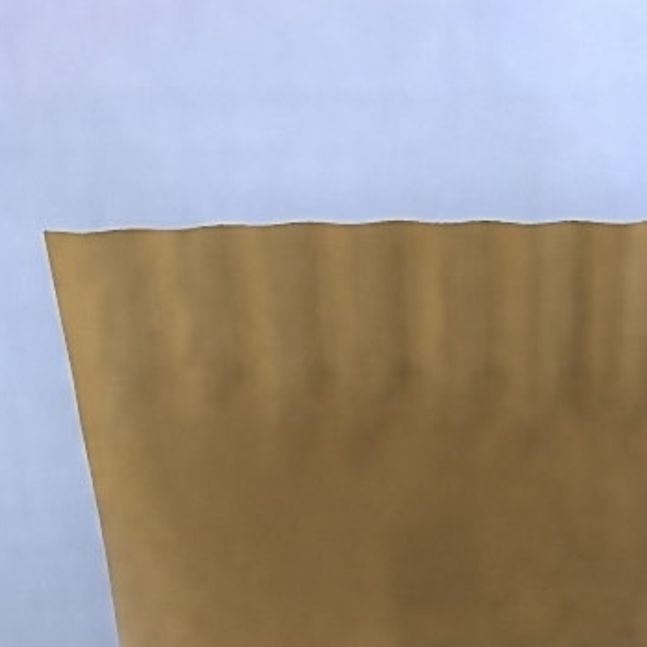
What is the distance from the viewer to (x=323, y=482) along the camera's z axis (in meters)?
0.067

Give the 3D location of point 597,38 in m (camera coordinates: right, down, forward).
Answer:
(0.020, -0.021, 0.126)

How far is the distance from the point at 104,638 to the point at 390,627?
0.084 metres

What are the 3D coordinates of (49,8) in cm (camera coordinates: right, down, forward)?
(-2.0, -2.3, 12.9)

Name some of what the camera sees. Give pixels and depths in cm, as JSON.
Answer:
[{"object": "gold foil packet", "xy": [418, 555], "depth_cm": 6.6}]

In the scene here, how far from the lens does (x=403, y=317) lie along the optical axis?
2.64 inches

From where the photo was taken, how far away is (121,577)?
0.070 m

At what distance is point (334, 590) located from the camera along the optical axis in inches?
2.64

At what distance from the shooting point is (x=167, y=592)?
0.226 feet

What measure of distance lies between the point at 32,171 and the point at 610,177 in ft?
0.145

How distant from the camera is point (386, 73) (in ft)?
0.421

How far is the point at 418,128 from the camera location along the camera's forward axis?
0.424ft

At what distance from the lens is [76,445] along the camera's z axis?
14.1 cm
